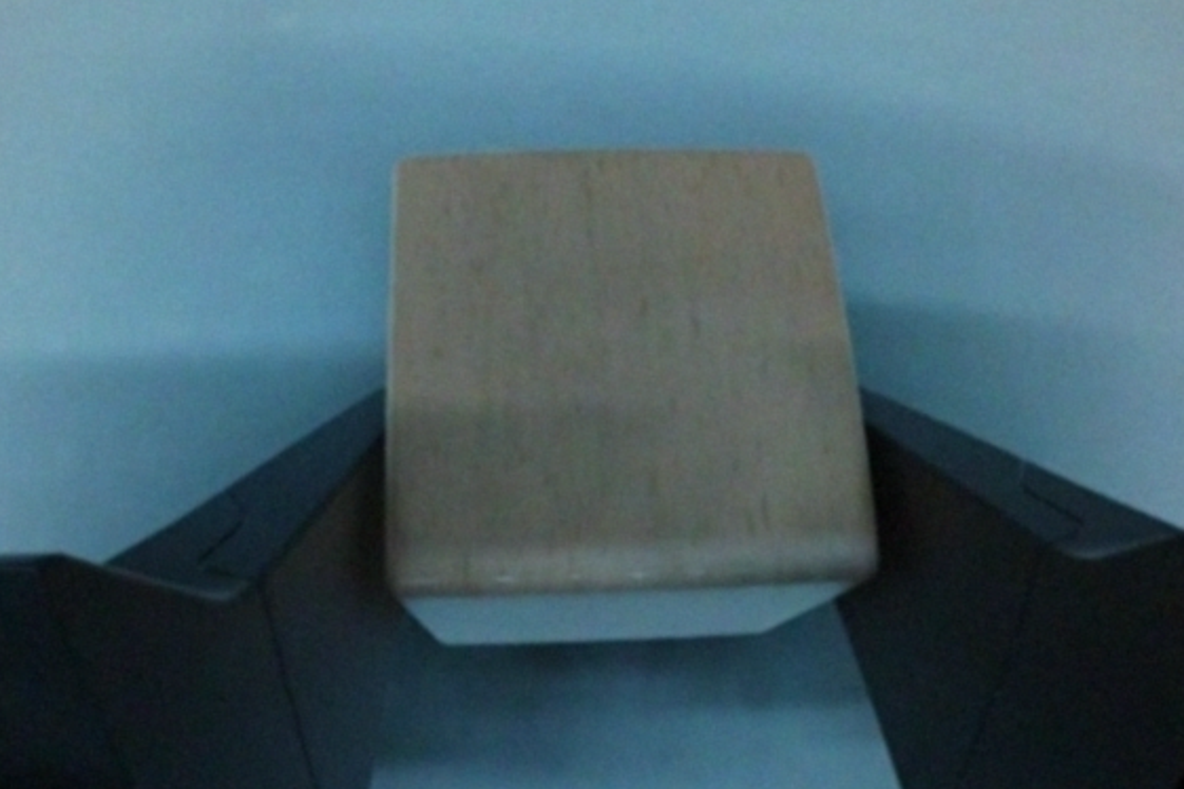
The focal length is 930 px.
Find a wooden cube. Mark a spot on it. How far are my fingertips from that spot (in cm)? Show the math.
Where the fingertips would meet: pixel (589, 422), depth ≈ 11.0 cm
Wooden cube: pixel (617, 463), depth ≈ 8.2 cm
Ahead = object depth − fingertip depth = 8.2 − 11.0 = -2.8 cm
Right of the fingertips ≈ 0.0 cm
Down from the fingertips ≈ 0.6 cm
Total distance = √(ahead² + right² + down²) = √((-2.8)² + 0.0² + 0.6²) = 2.9 cm
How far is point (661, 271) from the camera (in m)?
0.087
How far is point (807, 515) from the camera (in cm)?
8.0
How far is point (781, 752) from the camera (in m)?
0.134
